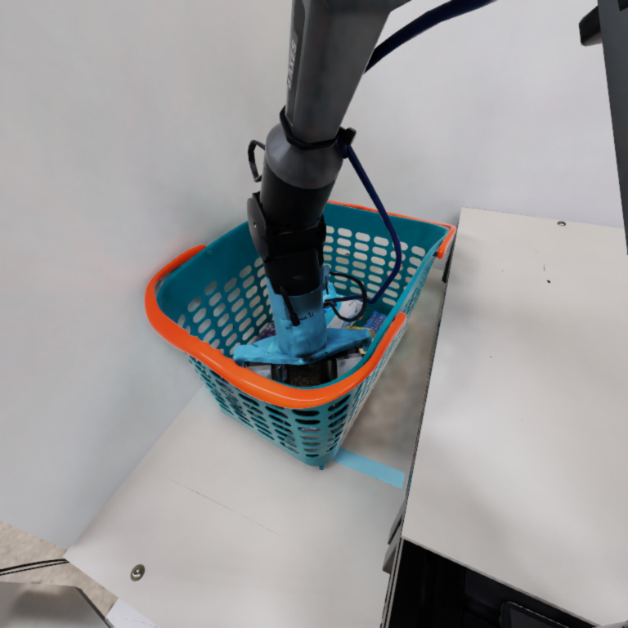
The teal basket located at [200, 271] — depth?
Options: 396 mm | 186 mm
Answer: 396 mm
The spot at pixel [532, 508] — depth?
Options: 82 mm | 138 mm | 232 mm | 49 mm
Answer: 232 mm
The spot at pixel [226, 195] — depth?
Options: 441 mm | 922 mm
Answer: 441 mm
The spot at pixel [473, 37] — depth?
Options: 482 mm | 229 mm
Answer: 482 mm
